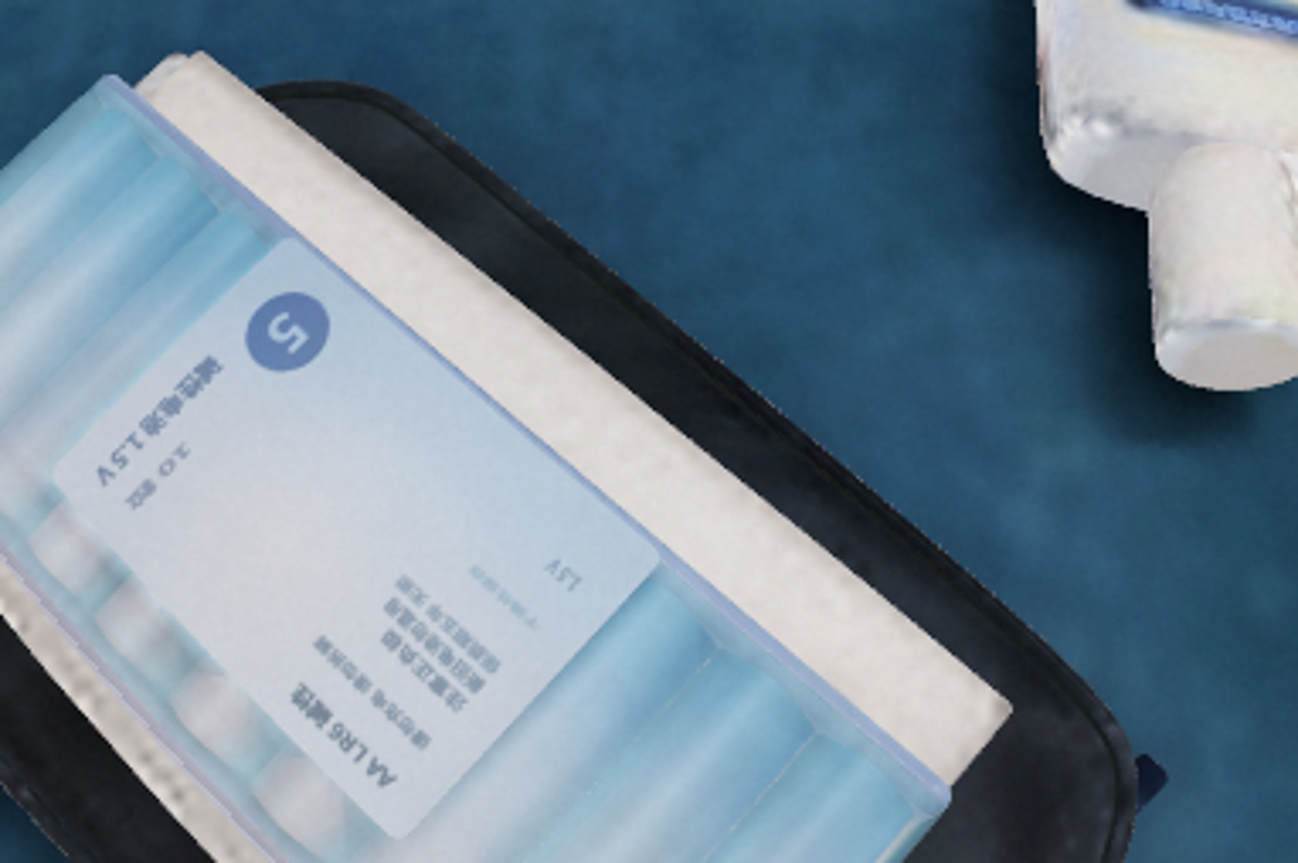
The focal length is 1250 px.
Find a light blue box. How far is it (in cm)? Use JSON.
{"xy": [392, 524], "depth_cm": 13.3}
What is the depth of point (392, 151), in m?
0.194
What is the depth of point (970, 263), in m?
0.234
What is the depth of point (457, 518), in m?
0.134
